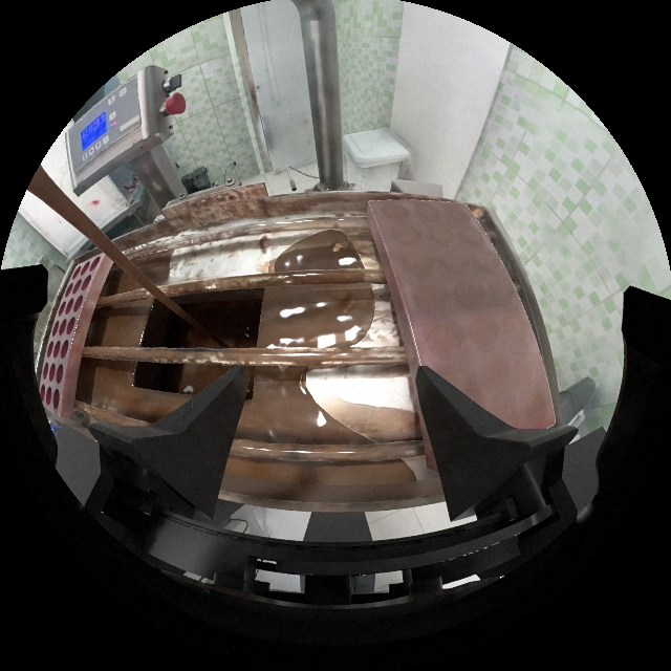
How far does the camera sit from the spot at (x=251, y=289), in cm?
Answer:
29.7 centimetres
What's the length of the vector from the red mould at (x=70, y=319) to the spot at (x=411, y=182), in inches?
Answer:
22.8 inches
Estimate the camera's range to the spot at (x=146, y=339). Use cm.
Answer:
26.3 centimetres
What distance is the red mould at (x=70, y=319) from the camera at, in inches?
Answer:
7.8 inches
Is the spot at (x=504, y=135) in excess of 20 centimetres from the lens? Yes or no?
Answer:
yes
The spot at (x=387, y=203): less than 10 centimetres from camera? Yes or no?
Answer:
no
